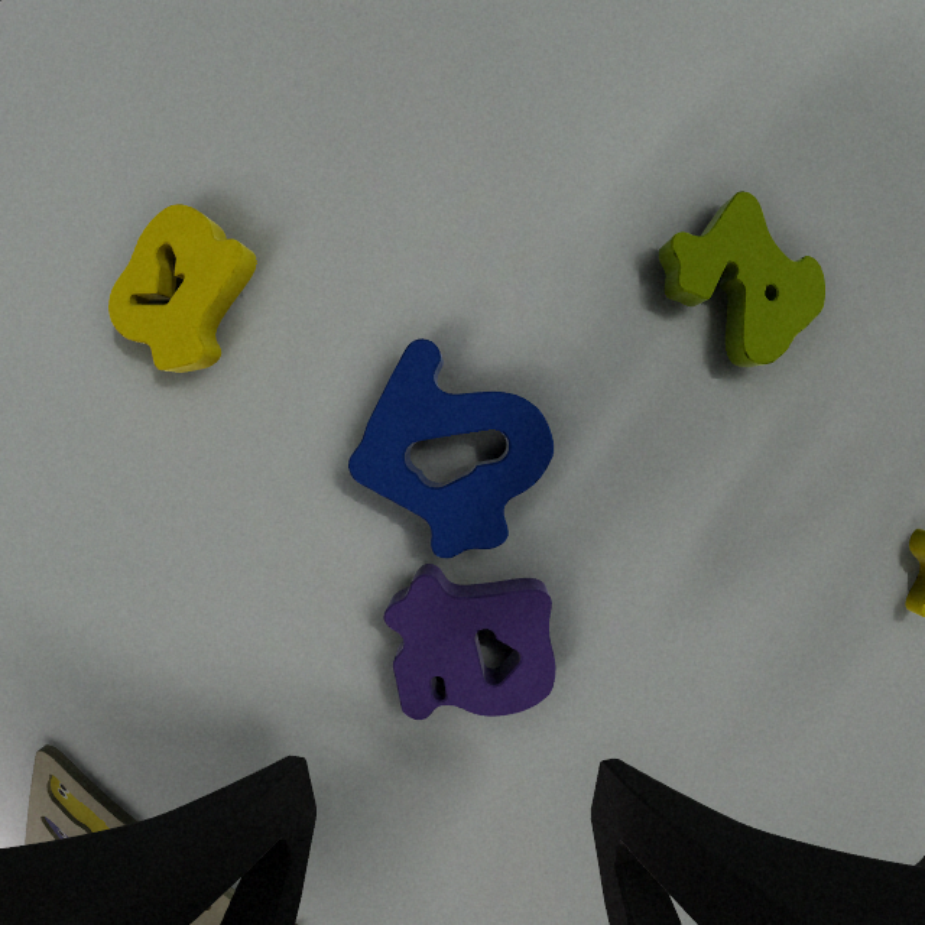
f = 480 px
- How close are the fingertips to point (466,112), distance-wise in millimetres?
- ~138 millimetres
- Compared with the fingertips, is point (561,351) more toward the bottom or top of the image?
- top
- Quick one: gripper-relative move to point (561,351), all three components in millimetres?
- 22 millimetres to the right, 75 millimetres up and 35 millimetres forward
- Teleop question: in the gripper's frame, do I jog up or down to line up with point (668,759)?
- down
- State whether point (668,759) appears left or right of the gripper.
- right
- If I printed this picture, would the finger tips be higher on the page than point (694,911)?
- yes
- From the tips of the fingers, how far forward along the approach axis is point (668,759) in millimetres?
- ~35 millimetres
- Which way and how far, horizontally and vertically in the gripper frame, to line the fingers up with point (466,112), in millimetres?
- 2 millimetres to the right and 134 millimetres up
